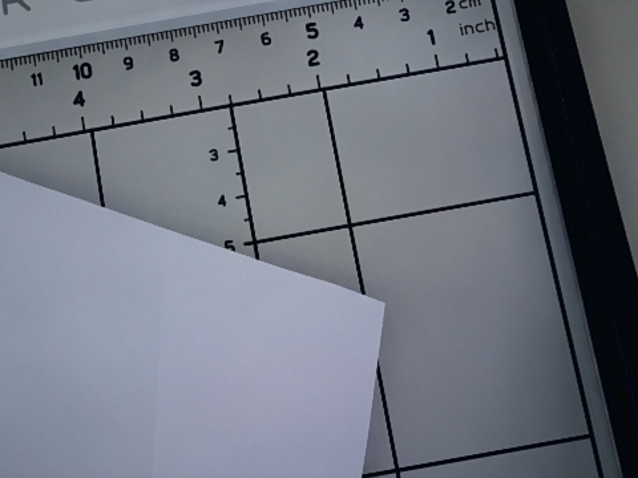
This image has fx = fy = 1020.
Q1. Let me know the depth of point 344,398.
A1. roughly 20.2 cm

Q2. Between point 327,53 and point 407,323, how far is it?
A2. roughly 6.0 cm

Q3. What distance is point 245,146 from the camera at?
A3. roughly 21.3 cm

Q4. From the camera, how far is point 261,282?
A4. roughly 20.5 cm

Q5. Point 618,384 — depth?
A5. roughly 20.8 cm

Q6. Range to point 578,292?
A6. roughly 20.8 cm

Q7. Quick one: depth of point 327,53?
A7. roughly 21.7 cm

